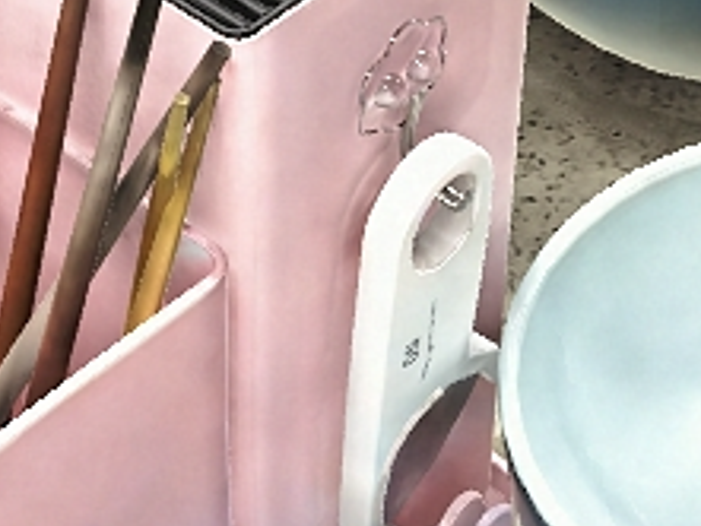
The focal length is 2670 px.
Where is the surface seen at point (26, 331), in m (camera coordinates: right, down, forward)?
(-0.066, 0.014, 0.549)

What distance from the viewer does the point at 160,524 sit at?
58.4 centimetres

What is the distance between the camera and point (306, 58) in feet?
1.738

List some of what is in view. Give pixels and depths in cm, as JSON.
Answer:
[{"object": "chopstick", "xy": [33, 245], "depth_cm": 55.4}, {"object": "white peeler", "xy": [394, 340], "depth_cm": 59.1}]

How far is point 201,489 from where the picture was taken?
591 mm

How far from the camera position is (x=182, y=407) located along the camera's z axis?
565 millimetres

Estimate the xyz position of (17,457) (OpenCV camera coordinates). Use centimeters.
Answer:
(-6.5, 3.8, 52.4)

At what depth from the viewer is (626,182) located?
668 mm

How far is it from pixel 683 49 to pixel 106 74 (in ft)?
0.930

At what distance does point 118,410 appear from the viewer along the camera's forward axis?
54.5 cm

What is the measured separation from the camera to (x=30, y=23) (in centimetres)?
55.9

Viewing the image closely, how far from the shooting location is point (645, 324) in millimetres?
685
